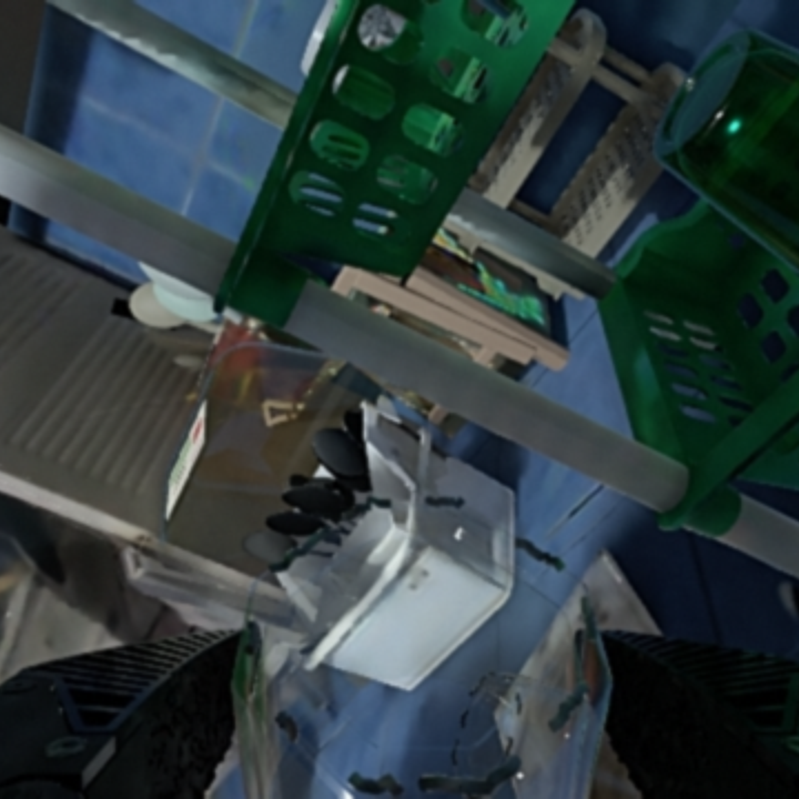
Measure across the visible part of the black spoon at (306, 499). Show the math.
Real span ≈ 5.2 cm
Opposite edges: (282, 499), (344, 499)
Span in the image = 344 - 282 = 62 px
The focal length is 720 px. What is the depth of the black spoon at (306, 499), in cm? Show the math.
Depth = focal length · real span / span in the image = 720 · 5.2 / 62 = 60.4 cm
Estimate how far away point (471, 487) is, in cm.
62.0
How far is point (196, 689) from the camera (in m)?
0.12
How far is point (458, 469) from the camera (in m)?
0.63
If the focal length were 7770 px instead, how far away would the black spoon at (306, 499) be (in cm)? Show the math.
Depth = focal length · real span / span in the image = 7770 · 5.2 / 62 = 651.7 cm
